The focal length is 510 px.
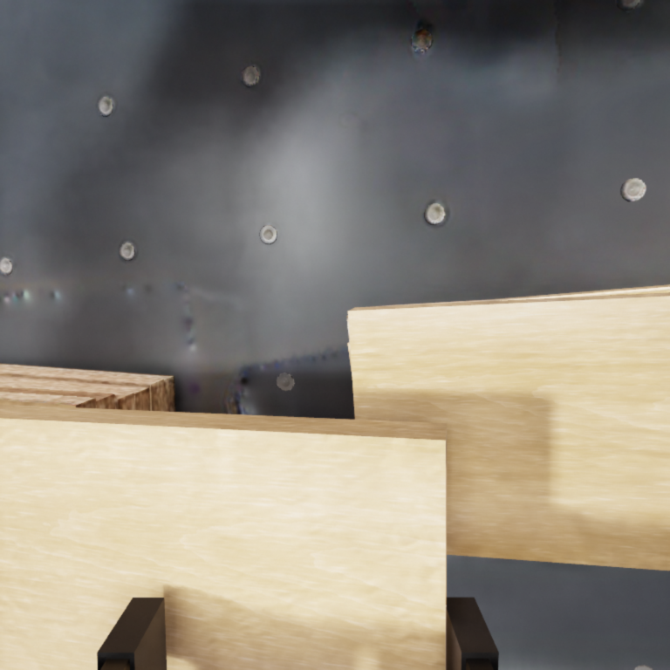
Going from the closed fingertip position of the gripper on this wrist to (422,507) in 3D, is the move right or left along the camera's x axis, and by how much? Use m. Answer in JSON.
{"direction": "right", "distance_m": 0.024}

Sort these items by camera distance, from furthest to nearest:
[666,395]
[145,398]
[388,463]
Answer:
[145,398], [666,395], [388,463]

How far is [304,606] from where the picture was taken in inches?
4.32

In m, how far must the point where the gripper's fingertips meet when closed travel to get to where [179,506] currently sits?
0.040

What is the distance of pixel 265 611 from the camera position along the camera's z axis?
112 millimetres

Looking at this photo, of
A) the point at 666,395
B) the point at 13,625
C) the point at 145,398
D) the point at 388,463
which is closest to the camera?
the point at 388,463

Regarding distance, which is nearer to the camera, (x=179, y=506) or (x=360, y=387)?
(x=179, y=506)

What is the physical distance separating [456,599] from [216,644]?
5.5 cm

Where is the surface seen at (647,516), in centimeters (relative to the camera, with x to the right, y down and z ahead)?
(10.1, 5.8, 16.4)

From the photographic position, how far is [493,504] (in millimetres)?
176

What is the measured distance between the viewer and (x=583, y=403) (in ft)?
0.537

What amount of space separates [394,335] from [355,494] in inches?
3.13

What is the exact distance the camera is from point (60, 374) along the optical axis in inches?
10.98

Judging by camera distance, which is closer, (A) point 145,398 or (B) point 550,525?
(B) point 550,525

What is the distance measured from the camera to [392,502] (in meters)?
0.103

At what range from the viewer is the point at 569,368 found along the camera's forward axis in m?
0.163

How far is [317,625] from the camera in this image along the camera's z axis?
10.9 centimetres

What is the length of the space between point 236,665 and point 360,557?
1.61 inches

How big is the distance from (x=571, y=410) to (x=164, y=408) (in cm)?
20.0

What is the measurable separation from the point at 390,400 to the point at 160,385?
0.143m

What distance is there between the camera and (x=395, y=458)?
0.102m

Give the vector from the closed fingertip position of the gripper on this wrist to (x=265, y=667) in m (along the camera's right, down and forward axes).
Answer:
(-0.009, 0.008, 0.001)

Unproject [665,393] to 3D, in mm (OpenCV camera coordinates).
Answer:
(102, 18, 157)

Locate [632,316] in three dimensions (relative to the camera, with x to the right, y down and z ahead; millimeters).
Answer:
(91, -6, 156)

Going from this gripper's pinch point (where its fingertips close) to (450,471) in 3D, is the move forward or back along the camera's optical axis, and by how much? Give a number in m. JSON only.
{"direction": "forward", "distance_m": 0.065}

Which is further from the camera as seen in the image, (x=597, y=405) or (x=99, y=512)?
(x=597, y=405)
